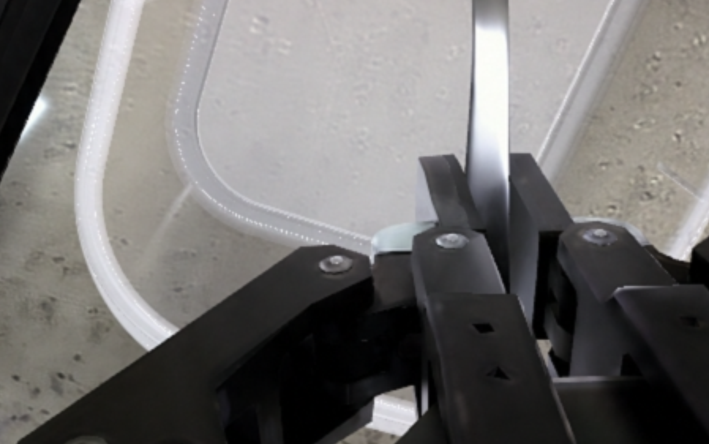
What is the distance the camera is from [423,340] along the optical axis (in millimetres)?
106

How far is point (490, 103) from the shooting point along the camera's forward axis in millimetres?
152

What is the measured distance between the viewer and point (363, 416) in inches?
4.95

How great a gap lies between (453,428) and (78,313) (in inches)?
7.34

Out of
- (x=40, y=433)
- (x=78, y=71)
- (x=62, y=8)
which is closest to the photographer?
(x=62, y=8)

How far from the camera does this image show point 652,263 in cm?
11.7

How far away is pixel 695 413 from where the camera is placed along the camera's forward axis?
0.083m

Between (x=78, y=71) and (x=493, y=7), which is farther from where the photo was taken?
(x=78, y=71)

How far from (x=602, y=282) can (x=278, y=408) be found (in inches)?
1.87

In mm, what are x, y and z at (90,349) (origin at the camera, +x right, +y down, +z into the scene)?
(-82, 40, 246)

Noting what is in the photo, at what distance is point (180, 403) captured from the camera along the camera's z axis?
9.1 cm

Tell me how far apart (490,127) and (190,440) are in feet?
0.294

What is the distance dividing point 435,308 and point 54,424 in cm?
4.6

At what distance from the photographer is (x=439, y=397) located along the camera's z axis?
0.091 meters

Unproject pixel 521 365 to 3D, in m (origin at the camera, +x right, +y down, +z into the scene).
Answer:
(0.018, 0.016, 0.089)

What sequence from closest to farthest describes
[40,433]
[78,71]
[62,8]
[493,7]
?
[62,8] → [40,433] → [493,7] → [78,71]

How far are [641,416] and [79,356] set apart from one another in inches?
7.70

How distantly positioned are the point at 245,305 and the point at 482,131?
0.065 m

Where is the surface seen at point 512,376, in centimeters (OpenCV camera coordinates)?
(1.7, 1.7, 8.7)

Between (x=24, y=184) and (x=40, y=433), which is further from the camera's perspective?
(x=24, y=184)

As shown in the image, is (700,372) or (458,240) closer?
(700,372)

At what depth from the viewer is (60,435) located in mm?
86

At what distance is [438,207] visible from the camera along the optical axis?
0.143 m
